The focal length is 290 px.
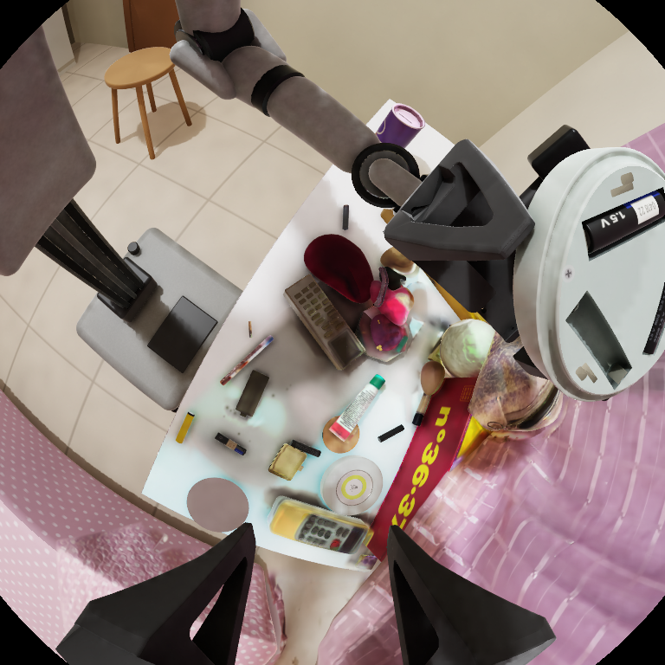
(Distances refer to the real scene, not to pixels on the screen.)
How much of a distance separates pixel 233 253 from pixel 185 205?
326 mm

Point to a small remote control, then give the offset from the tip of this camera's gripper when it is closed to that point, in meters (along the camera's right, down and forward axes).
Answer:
(338,337), offset (0.012, -0.076, 0.298)

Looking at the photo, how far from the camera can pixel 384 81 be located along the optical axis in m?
1.02

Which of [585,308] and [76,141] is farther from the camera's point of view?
[76,141]

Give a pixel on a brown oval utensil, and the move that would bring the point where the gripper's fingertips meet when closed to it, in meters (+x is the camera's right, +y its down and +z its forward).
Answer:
(433,377), offset (0.157, -0.015, 0.322)

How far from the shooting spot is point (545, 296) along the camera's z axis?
0.218 feet

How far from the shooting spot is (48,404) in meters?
0.77

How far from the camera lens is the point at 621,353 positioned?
2.73 inches

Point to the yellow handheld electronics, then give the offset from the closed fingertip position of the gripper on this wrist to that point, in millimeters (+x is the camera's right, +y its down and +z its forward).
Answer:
(335,529), offset (9, 190, 243)

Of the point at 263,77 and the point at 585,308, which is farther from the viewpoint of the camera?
the point at 263,77

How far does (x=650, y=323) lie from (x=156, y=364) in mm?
990

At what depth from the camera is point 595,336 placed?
0.07 m

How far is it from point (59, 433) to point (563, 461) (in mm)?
1504

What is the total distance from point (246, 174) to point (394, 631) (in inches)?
60.40

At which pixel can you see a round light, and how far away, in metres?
(347, 485), 0.364 metres

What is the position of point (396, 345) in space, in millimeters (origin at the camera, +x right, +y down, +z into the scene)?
(94, 20, 426)

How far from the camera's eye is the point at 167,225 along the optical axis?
1.04 metres

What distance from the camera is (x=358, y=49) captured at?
0.89m

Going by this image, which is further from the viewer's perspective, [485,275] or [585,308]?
[485,275]

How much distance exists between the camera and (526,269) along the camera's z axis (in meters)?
0.07

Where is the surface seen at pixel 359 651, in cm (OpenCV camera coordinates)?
(3.4, 39.5, 20.4)
